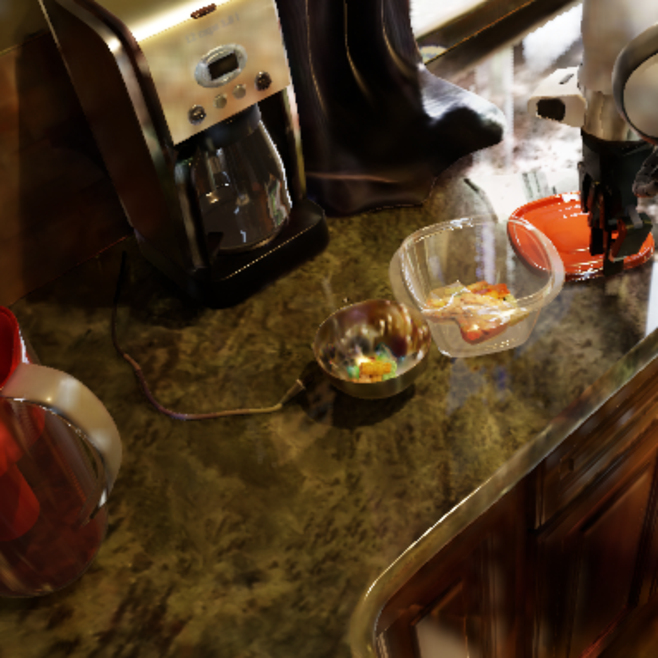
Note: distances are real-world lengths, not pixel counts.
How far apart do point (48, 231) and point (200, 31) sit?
0.383m

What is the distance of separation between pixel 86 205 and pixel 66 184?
0.138 feet

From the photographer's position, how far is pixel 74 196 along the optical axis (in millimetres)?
1055

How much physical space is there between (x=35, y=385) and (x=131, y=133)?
37.5 cm

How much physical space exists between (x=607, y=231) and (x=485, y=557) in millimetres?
369

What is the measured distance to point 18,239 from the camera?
103.0 cm

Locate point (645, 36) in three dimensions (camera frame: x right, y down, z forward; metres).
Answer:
(0.237, -0.219, 0.606)

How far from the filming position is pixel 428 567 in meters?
0.766

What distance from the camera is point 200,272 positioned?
97.5cm

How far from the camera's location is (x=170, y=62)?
2.604ft

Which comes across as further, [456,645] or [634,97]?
[456,645]

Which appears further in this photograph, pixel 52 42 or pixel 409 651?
pixel 52 42

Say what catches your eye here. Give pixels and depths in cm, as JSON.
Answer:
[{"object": "clear plastic container", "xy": [480, 258], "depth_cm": 91.6}, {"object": "shiny bowl", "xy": [390, 337], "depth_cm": 87.6}, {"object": "power cord", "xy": [294, 394], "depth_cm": 84.5}, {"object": "pitcher", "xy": [35, 492], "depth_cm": 64.3}]

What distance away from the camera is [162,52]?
784mm

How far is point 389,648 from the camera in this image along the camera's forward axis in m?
0.820

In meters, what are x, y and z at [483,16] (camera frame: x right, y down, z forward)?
(0.270, -0.545, 1.415)

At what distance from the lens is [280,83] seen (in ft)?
2.908

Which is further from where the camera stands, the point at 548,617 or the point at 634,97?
the point at 548,617
